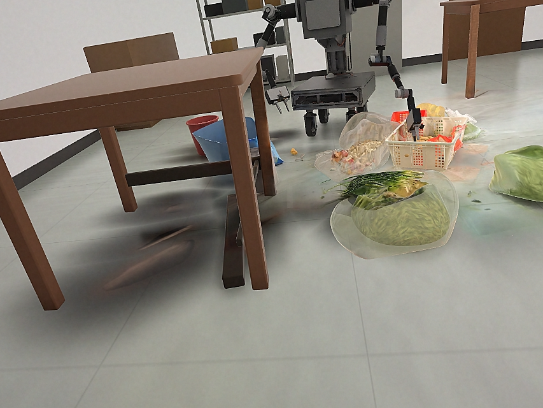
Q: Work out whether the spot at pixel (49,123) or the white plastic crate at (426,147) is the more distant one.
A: the white plastic crate at (426,147)
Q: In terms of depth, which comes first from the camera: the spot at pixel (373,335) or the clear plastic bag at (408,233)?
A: the spot at pixel (373,335)
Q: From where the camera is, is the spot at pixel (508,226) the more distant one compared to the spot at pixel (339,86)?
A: no
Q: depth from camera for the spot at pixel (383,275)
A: 1.36 metres
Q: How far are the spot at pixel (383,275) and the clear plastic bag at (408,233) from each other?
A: 0.18 metres
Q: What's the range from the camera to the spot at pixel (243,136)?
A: 1.15 metres
